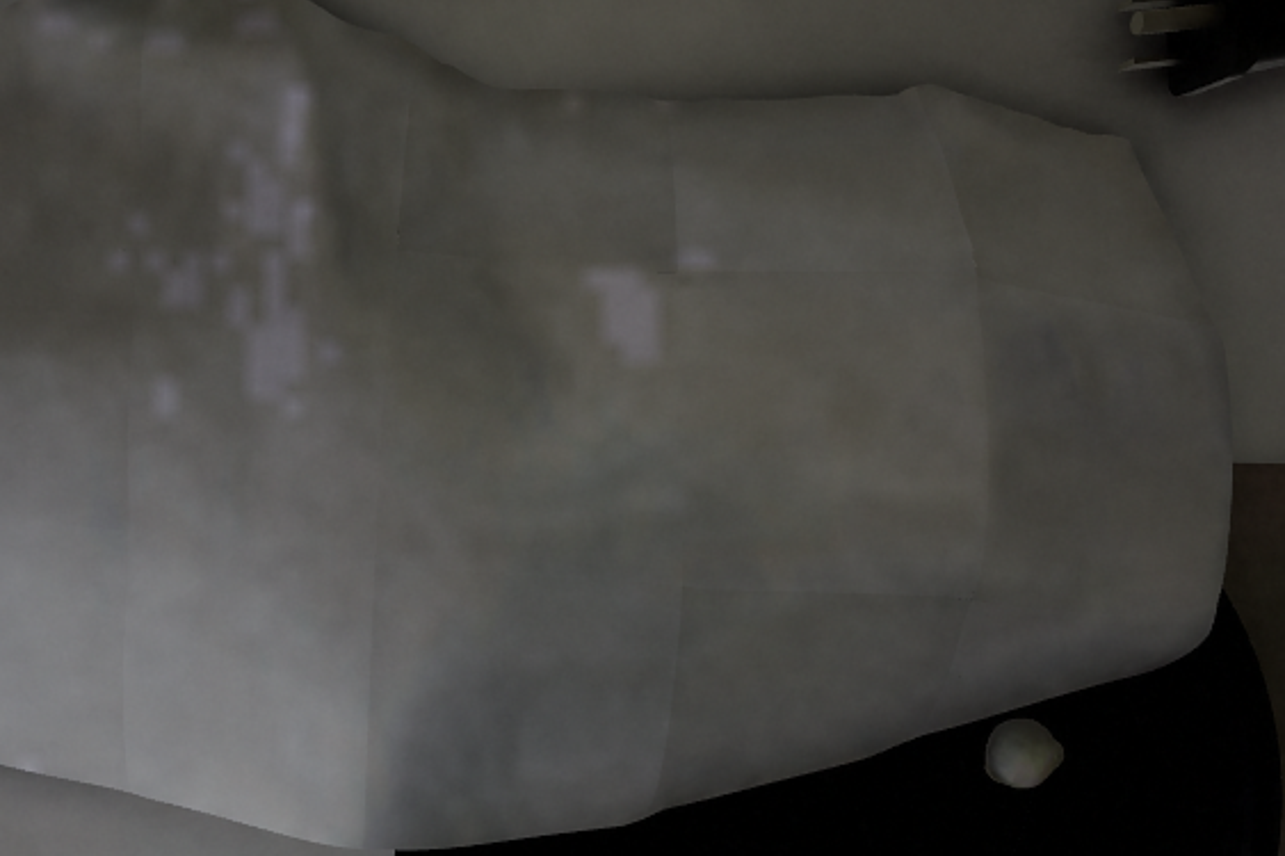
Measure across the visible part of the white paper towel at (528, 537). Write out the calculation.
Real size ≈ 16.0 cm
Edges: (502, 840), (567, 89)
Apparent size = √((567 − 502)² + (840 − 89)²) = 754 px
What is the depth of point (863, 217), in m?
0.218
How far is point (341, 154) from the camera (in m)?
0.221
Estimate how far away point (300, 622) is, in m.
0.210
